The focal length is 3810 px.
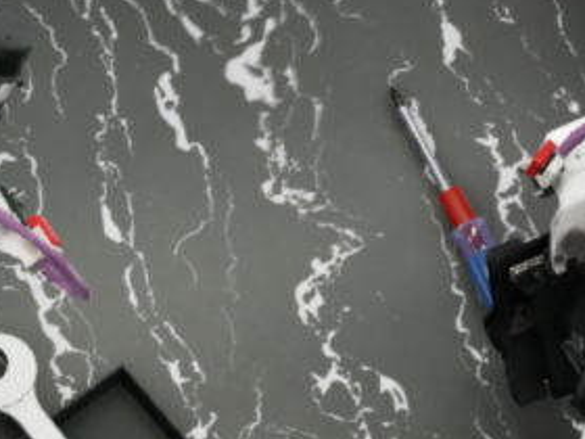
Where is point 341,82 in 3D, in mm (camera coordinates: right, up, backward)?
(30, 84, -2332)

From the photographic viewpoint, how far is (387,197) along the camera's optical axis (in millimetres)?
2303

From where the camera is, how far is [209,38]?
2337mm

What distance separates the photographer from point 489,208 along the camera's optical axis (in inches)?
90.81

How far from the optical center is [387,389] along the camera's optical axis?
2252mm

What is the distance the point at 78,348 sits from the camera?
224.5cm

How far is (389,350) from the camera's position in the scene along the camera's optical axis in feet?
7.423

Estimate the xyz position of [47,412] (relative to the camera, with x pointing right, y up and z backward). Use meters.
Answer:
(-0.144, -0.113, -2.227)

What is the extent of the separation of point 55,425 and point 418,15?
365mm

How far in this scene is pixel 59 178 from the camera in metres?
2.289

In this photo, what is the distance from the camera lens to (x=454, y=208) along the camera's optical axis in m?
2.284

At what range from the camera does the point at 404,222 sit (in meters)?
2.298

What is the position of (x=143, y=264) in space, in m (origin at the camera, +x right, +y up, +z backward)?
(-0.089, -0.027, -2.271)
